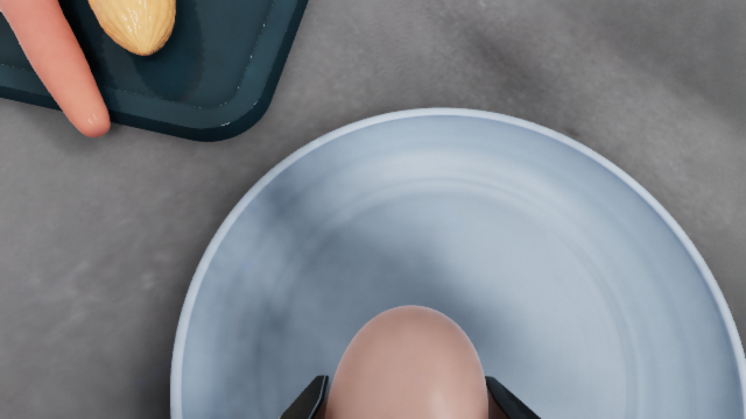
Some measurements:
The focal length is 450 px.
gripper tip distance to the red carrot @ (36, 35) - 0.208 m.
